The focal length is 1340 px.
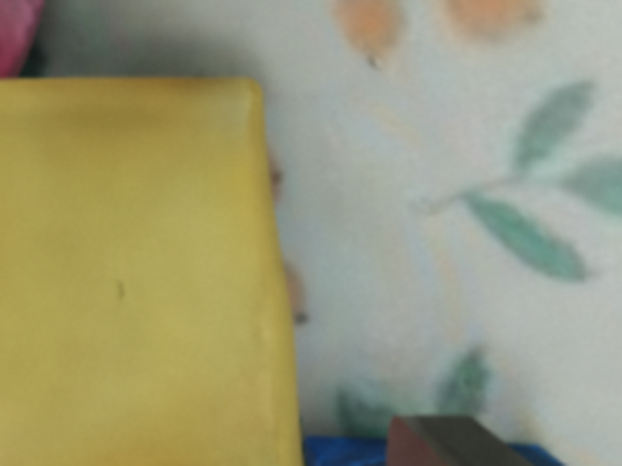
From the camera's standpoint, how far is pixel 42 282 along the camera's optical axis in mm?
293

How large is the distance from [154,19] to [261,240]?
0.072 meters

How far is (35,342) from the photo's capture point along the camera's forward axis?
0.955 ft

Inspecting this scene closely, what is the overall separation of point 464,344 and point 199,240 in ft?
0.306

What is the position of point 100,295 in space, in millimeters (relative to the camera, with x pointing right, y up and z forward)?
(-47, -14, 298)

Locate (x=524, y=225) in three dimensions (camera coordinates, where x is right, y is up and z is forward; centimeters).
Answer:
(5.6, 0.2, 36.9)

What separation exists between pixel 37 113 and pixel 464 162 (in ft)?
0.407

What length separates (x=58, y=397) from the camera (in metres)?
0.293

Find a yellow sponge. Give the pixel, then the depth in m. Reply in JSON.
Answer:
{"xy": [141, 196], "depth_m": 0.302}

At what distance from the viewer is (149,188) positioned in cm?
30.3

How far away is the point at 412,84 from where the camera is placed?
1.186ft

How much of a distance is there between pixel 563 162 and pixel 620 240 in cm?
2.6

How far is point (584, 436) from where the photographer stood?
37.6cm

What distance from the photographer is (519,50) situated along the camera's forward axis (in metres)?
0.365

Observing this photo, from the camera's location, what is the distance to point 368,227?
0.363 metres
